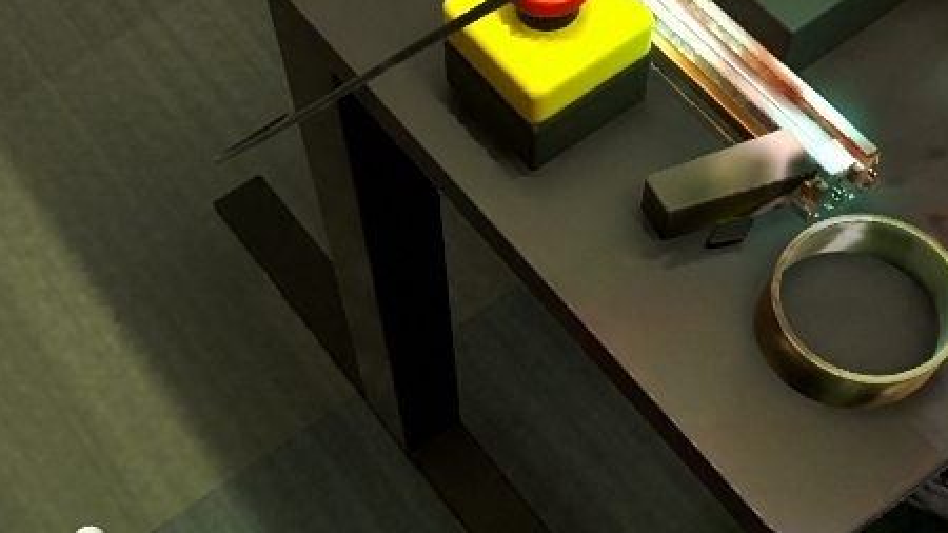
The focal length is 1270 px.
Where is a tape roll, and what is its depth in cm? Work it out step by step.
Position in the image: (917, 245)
Opposite edges: (819, 402), (903, 221)
Size in pixels = sqrt((903 - 819)^2 + (402 - 221)^2) = 200 px
Physical size ≈ 9.0 cm
Depth = focal length * physical size / size in pixels = 1270 * 9.0 / 200 = 57.1 cm
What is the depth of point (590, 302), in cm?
58.2
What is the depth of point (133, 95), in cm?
172.5
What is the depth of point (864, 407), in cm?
54.6
